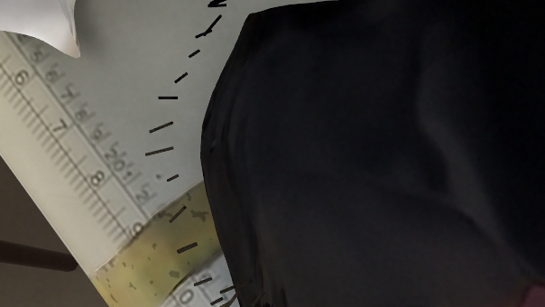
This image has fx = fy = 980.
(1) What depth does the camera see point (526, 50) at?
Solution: Approximately 27.7 centimeters.
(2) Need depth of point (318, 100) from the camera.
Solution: Approximately 28.1 centimeters.
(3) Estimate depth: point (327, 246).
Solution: Approximately 27.4 centimeters.
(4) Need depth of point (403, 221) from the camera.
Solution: Approximately 26.5 centimeters.
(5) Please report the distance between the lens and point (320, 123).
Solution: Approximately 27.6 centimeters.
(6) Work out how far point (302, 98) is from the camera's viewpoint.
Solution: Approximately 28.6 centimeters.
